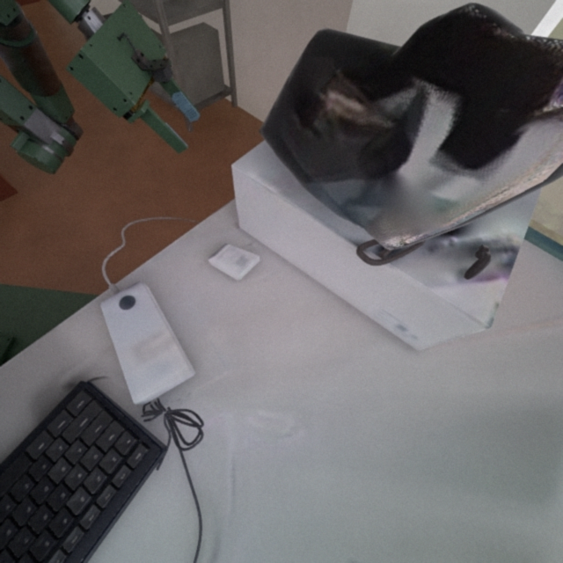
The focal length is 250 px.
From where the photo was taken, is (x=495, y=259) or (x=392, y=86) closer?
(x=392, y=86)

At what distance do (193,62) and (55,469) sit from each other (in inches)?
73.99

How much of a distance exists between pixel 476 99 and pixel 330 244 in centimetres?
18.5

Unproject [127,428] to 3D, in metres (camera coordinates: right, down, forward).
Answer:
(-0.177, 0.169, 0.290)

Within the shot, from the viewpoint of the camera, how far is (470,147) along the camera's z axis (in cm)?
15.5

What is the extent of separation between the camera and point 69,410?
0.288 metres

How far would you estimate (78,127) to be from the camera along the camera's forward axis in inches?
21.08

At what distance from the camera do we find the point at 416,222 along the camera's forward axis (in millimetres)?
209

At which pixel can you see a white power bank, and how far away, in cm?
(141,351), 31.5 cm

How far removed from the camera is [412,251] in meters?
0.281

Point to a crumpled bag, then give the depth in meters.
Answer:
(477, 155), 0.154 meters

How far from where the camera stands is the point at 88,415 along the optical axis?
28.6 cm

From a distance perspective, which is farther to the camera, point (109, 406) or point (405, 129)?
point (109, 406)

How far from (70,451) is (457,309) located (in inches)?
17.13

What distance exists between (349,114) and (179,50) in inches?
66.23

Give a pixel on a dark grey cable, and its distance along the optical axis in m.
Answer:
(201, 435), 0.258 m

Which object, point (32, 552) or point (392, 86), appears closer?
point (392, 86)

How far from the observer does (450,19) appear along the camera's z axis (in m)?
0.158

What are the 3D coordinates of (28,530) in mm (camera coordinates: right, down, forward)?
(-241, 236, 240)

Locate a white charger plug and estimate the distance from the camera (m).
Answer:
[232,261], 0.385 m

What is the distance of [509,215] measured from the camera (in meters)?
0.322
